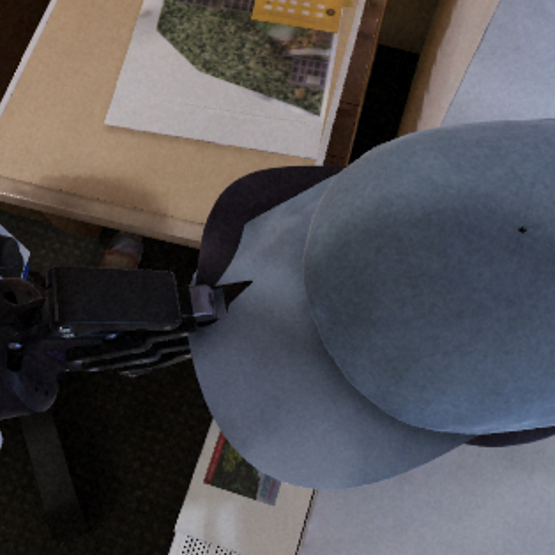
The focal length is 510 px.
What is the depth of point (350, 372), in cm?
24.1
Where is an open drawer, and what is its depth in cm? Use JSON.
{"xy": [78, 174], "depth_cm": 51.9}
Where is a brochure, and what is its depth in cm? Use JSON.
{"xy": [184, 41], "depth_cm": 56.4}
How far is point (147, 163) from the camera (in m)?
0.524
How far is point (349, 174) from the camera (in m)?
0.246
